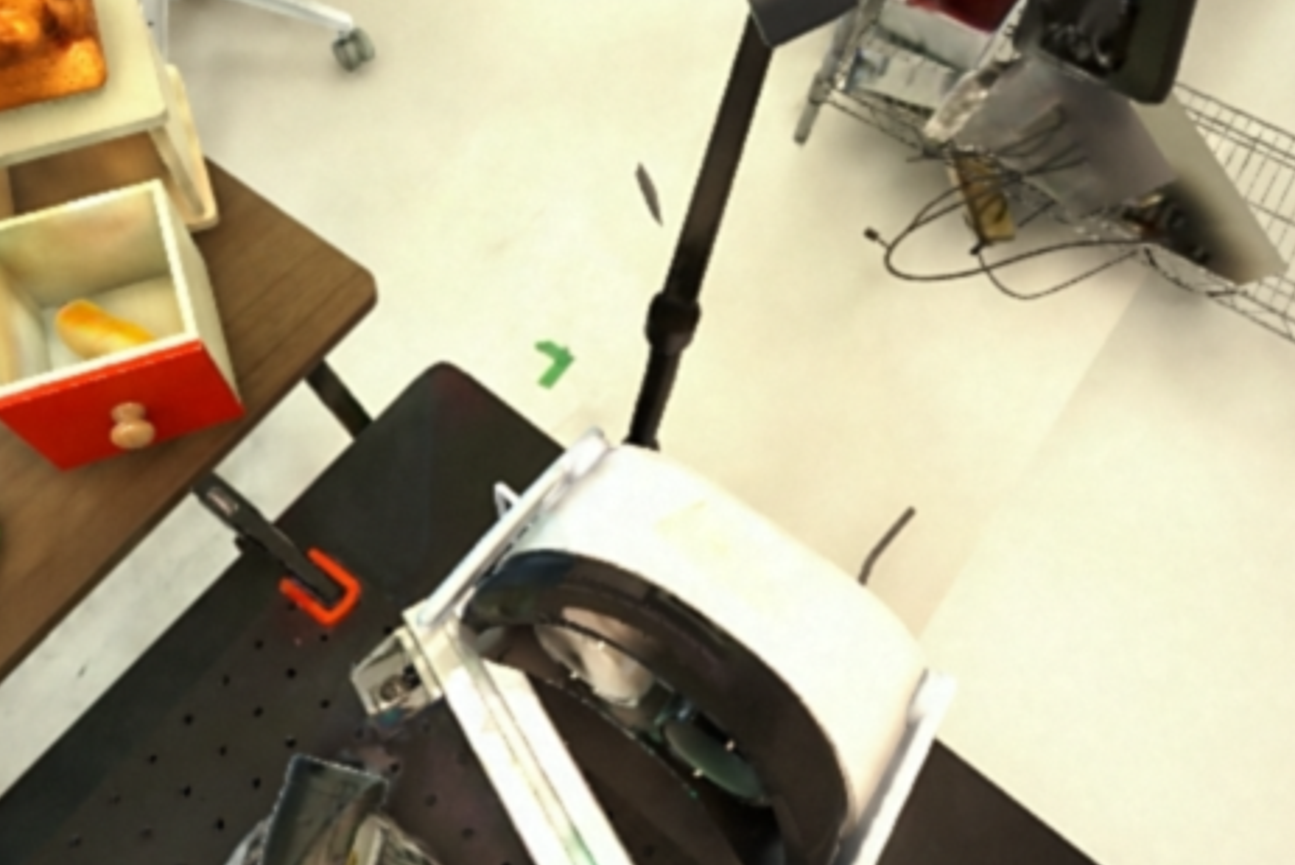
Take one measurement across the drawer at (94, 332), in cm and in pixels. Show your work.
Actual span ≈ 15.1 cm
Edge pixels: (61, 204), (126, 450)
Span in pixels = sqrt((126 - 61)^2 + (450 - 204)^2) = 254 px
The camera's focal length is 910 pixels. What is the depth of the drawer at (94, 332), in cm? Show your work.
Depth = focal length * actual span / span in pixels = 910 * 15.1 / 254 = 54.1 cm
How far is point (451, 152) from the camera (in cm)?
155.8
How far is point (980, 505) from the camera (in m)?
1.312
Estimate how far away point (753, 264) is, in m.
1.474
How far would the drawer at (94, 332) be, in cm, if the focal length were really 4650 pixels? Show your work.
Depth = focal length * actual span / span in pixels = 4650 * 15.1 / 254 = 276.4 cm
